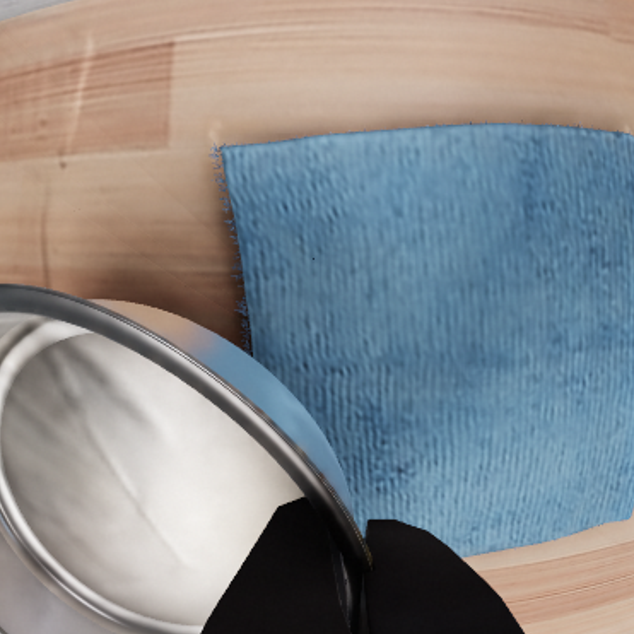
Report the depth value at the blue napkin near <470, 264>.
9.6 centimeters

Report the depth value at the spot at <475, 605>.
4.6 centimeters

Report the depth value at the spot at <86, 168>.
10.6 centimeters

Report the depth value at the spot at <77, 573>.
9.4 centimeters

